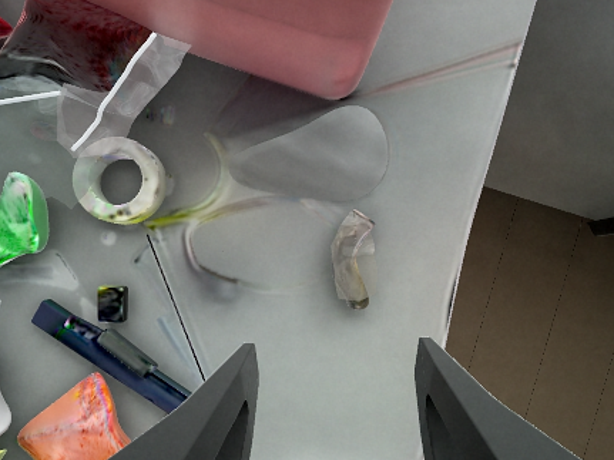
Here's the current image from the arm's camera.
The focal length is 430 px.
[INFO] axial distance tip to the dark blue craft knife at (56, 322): 8.0 cm
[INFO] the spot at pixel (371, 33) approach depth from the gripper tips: 9.0 cm
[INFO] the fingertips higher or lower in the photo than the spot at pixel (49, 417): higher
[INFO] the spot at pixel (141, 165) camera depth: 20.9 cm
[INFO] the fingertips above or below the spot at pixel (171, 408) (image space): above
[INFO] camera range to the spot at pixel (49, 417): 20.8 cm
